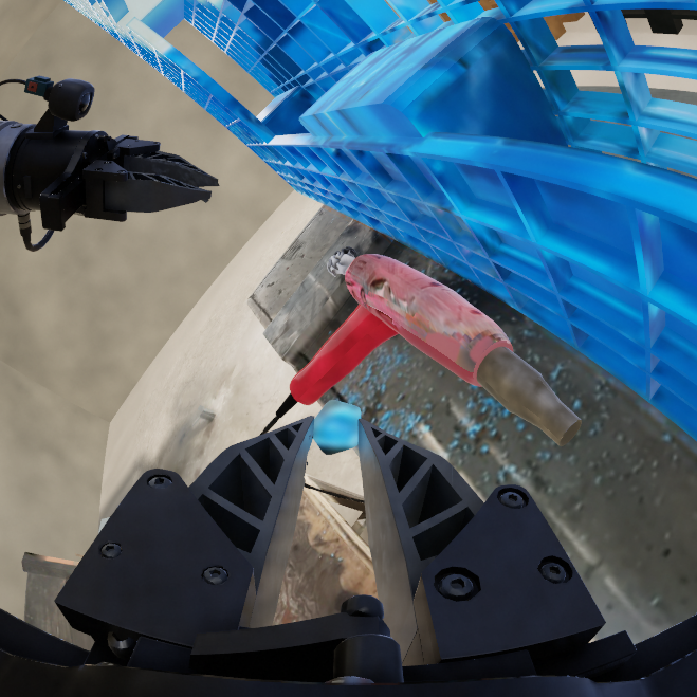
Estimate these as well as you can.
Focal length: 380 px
How far is pixel (443, 348) from where the picture was taken?
1) 16.6 cm 2) 9.5 cm 3) 5.4 cm 4) 28.9 cm
4
How far is the red heat gun seen at (389, 288) from me, looking through this camera?
1) 72.0 cm 2) 34.5 cm
2
Depth of pixel (191, 10) from the viewer?
1) 26.7 cm 2) 8.7 cm 3) 46.6 cm 4) 15.3 cm
3
Between the red heat gun seen at (389, 288) and the grey board seen at (310, 310), how far is it?
1) 19.2 cm 2) 9.2 cm
1
depth check: the grey board seen at (310, 310) beyond the blue plastic pallet seen at (390, 114)?
1) No 2) Yes
2
Tell me how far into the scene the small blue chip seen at (333, 433) sits, measured from the camera.
1) 21.6 cm 2) 39.4 cm 3) 11.8 cm
3
Find the distance between pixel (191, 10) and the blue plastic pallet seen at (390, 114).
1) 63.2 cm 2) 137.3 cm
1
